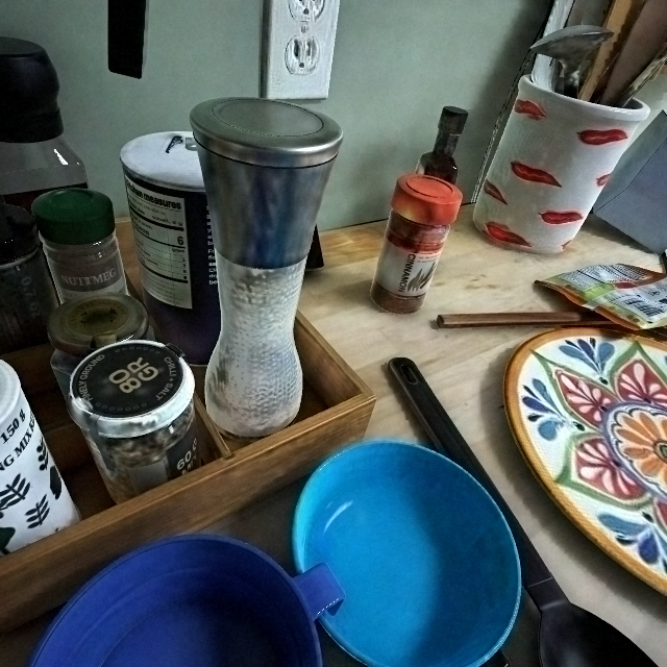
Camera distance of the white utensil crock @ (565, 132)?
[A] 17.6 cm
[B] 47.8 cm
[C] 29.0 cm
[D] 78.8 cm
B

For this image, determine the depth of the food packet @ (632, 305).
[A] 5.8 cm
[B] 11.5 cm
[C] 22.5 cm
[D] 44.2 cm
D

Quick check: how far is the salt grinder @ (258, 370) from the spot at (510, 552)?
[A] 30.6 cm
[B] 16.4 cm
B

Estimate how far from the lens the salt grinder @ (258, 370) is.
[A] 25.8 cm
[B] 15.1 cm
A

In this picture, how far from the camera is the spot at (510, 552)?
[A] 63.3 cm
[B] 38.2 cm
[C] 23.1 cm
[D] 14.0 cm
C

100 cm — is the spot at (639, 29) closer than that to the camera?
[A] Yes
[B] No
A

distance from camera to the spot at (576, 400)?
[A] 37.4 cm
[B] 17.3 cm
A

